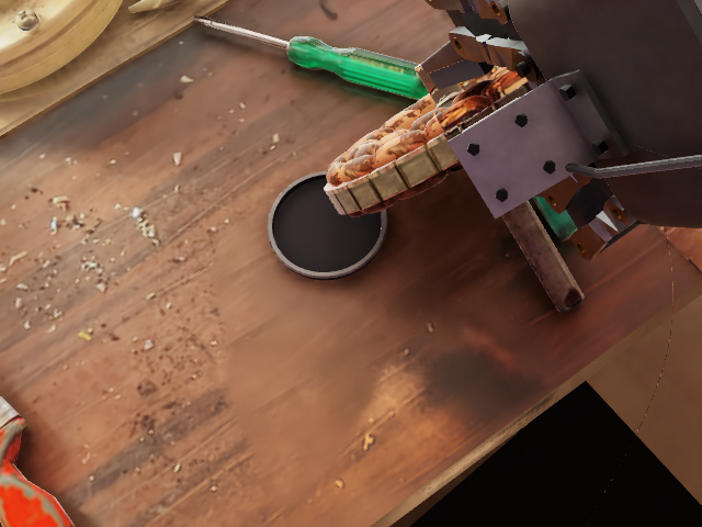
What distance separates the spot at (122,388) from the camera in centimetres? 55.0
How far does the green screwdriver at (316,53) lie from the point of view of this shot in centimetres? 60.3
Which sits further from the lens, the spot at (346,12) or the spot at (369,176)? spot at (346,12)
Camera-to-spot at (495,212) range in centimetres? 36.6
